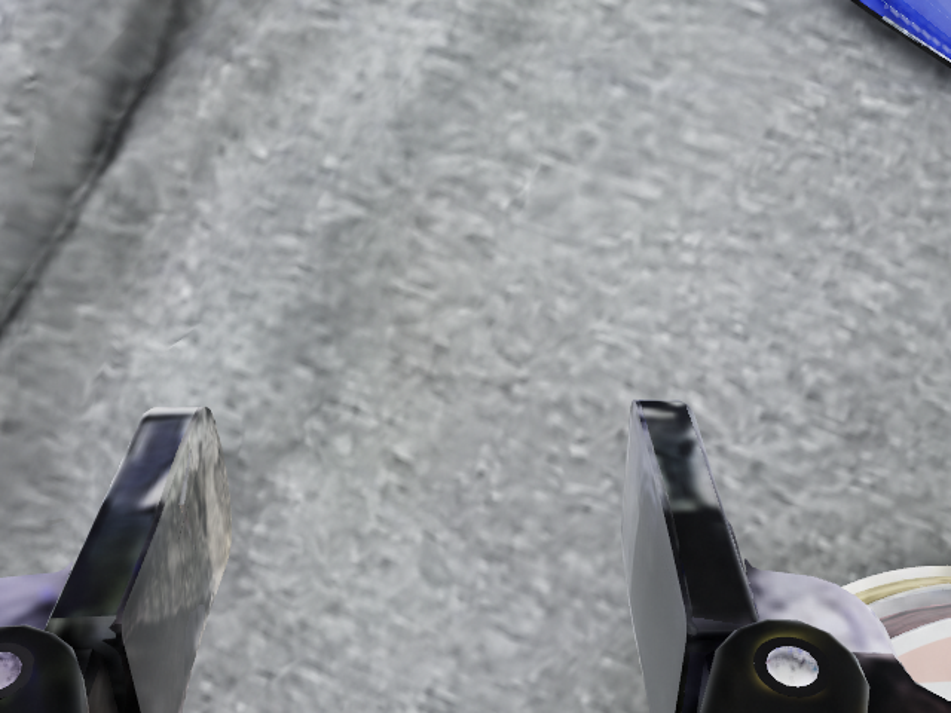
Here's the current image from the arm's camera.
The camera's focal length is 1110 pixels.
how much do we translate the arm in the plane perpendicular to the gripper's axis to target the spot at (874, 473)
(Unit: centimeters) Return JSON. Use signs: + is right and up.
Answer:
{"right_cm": 8.7, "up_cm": -5.3}
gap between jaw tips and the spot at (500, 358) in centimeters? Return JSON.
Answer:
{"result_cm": 9.8}
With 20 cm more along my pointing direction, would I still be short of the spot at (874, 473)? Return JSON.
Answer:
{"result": false}
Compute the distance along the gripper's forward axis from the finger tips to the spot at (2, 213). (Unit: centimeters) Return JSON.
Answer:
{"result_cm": 9.4}
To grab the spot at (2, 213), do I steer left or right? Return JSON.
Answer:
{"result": "left"}
